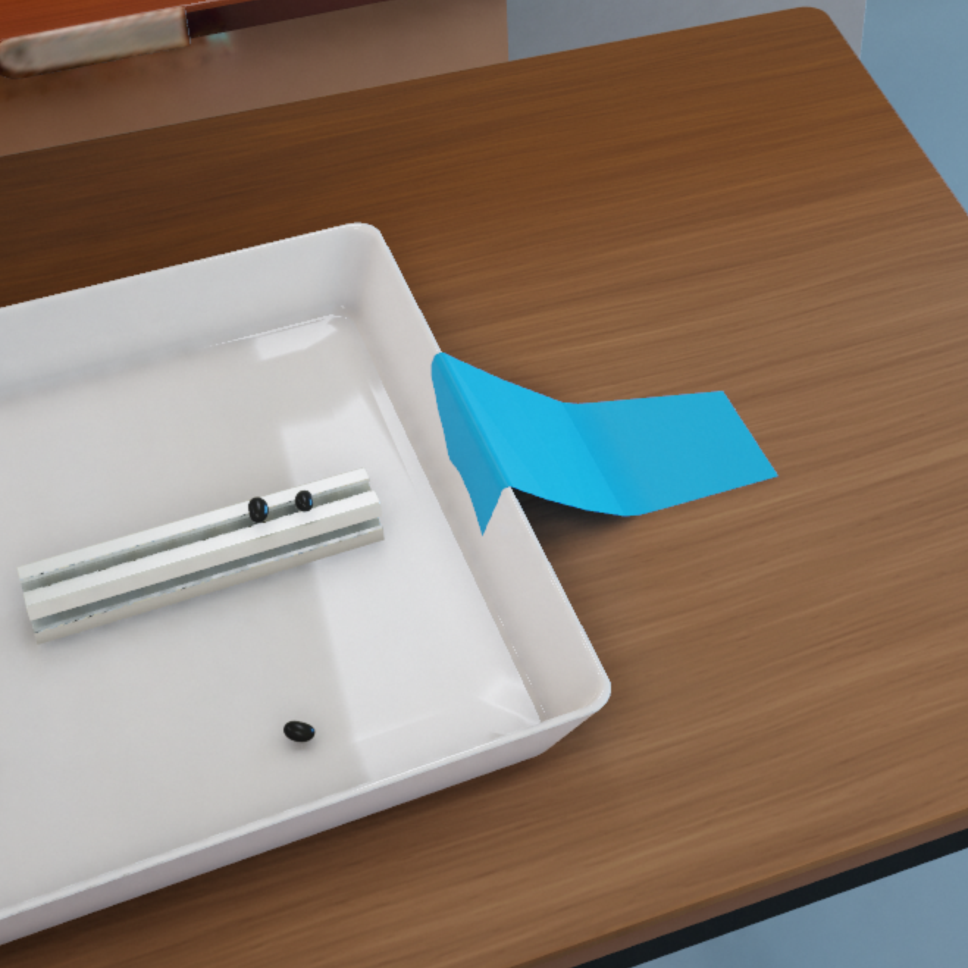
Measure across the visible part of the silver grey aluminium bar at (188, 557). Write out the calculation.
Actual size ≈ 12.1 cm
Edge pixels: (26, 606), (378, 500)
Size in pixels = √((378 − 26)² + (606 − 500)²) = 368 px
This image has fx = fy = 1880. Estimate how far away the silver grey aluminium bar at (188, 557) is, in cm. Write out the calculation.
Depth = focal length × actual size / size in pixels = 1880 × 12.1 / 368 = 61.8 cm
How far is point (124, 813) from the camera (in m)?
0.589
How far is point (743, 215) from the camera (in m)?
0.832
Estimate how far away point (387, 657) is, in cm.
63.8
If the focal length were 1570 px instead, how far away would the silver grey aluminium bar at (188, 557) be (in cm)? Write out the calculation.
Depth = focal length × actual size / size in pixels = 1570 × 12.1 / 368 = 51.6 cm
